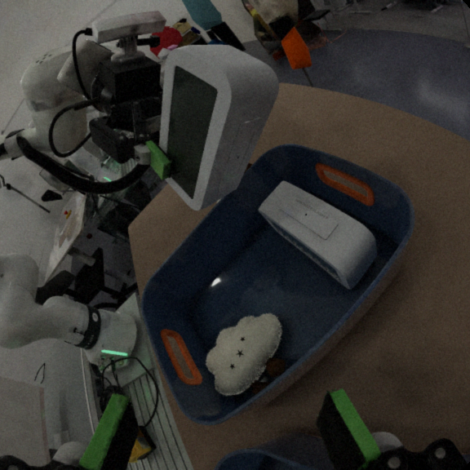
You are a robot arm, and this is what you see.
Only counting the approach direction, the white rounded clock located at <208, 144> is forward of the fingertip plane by 8.2 centimeters.
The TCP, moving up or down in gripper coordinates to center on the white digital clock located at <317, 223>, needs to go 6.6 centimeters up.
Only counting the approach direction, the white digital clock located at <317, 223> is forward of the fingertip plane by 12.9 centimeters.
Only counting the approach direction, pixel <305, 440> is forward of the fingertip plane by 4.4 centimeters.
